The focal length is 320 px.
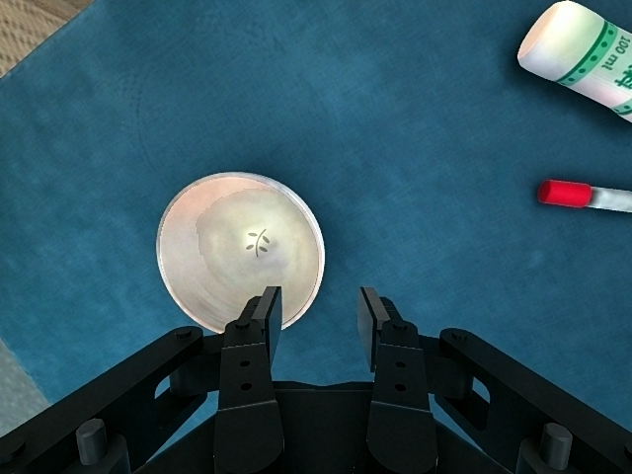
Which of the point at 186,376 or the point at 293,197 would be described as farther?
the point at 293,197

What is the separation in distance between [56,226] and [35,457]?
298 millimetres

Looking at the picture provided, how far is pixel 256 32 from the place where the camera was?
23.5 cm

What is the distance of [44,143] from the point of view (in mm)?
275

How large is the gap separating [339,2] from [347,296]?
0.719 ft

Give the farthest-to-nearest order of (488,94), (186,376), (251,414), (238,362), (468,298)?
(468,298), (488,94), (186,376), (238,362), (251,414)

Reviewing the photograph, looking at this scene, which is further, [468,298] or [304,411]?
[468,298]

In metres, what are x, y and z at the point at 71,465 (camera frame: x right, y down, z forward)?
(-0.051, 0.048, 0.068)

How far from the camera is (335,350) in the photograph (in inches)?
11.21

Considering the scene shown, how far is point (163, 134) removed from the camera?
261 millimetres

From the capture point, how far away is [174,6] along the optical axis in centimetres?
23.8

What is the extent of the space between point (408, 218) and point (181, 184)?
0.614ft

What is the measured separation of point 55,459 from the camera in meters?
0.065

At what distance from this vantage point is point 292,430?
0.069 meters

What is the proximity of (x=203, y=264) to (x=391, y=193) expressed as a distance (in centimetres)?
15.9

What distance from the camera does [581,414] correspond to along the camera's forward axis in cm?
7.3

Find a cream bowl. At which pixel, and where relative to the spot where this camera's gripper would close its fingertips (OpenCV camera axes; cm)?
[214,231], offset (-8.3, -3.9, 10.8)

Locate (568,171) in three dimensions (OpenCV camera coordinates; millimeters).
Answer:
(180, -47, 230)
